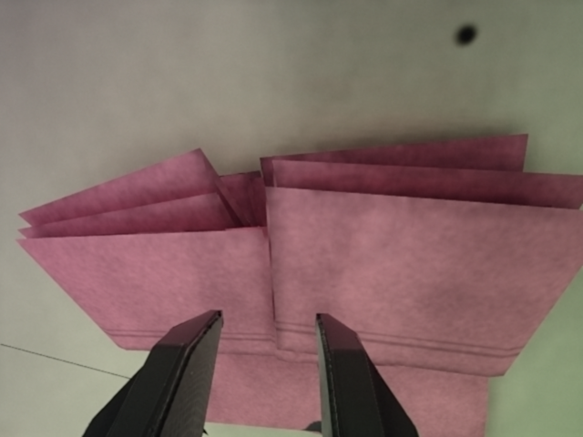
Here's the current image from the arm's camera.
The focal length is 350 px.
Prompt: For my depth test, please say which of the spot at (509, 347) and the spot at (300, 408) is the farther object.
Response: The spot at (300, 408)

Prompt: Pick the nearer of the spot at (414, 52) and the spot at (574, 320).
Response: The spot at (414, 52)

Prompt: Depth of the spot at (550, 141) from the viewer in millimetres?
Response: 118 mm

